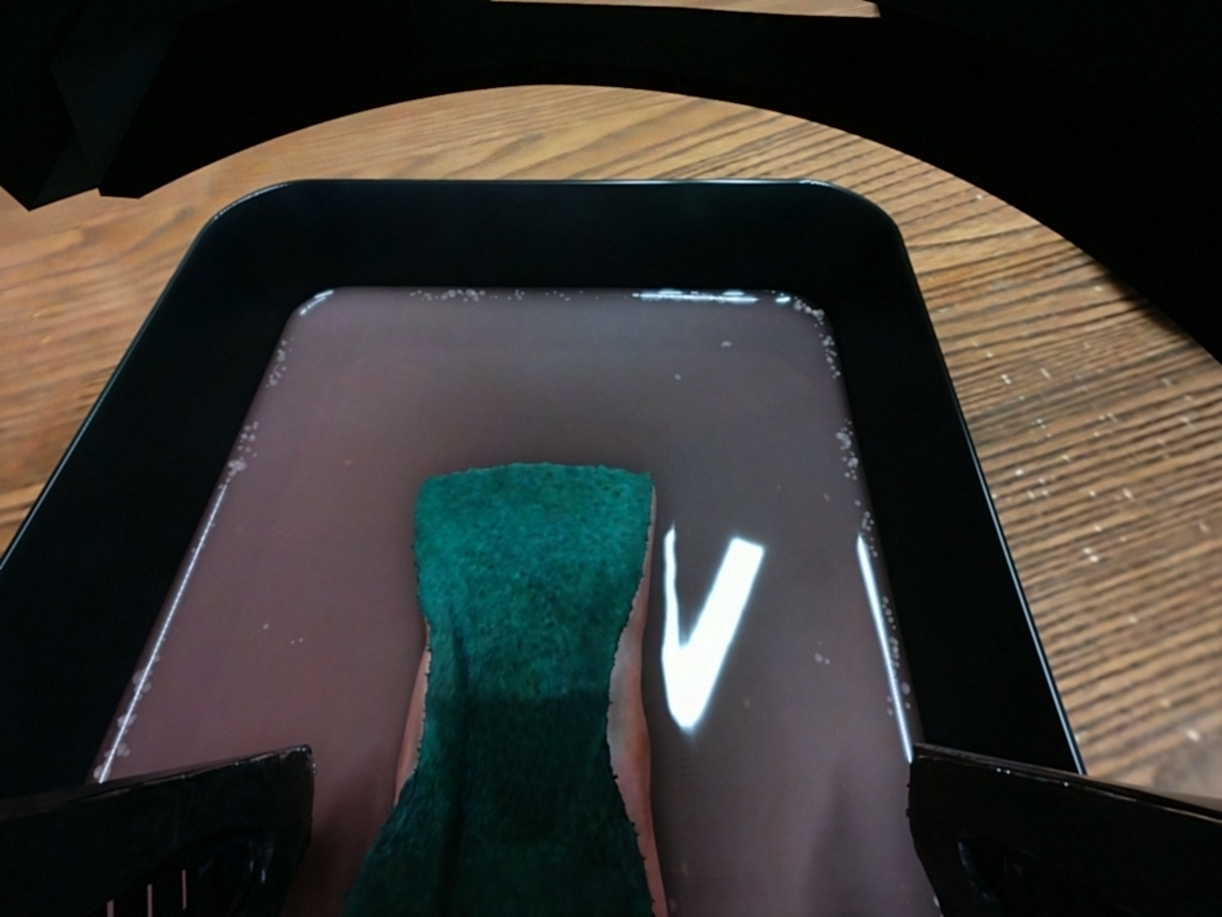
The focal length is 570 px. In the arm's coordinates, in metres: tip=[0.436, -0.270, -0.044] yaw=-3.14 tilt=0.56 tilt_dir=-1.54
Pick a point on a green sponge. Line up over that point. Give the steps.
Green sponge: at (569, 600)
Where the gripper would land: (608, 792)
Error right in the picture ~ -0.008 m
Error up in the picture ~ 0.033 m
Picture right, in the arm's axes = (cos(yaw), sin(yaw)) = (cos(-3.14), sin(-3.14)) = (-1.000, -0.002)
Picture up, in the arm's axes = (-sin(yaw), cos(yaw)) = (0.002, -1.000)
Move = error right * picture right + error up * picture up = -0.008 * (-1.000, -0.002) + 0.033 * (0.002, -1.000) = (0.008, -0.033) m
Goal = tip + move = (0.436, -0.270) + (0.008, -0.033) = (0.444, -0.303) m
Length of the move = sqrt(0.008**2 + (-0.033)**2) = 0.034 m
Lined up already (within 0.02 m)? 0.034 >= 0.02, so no
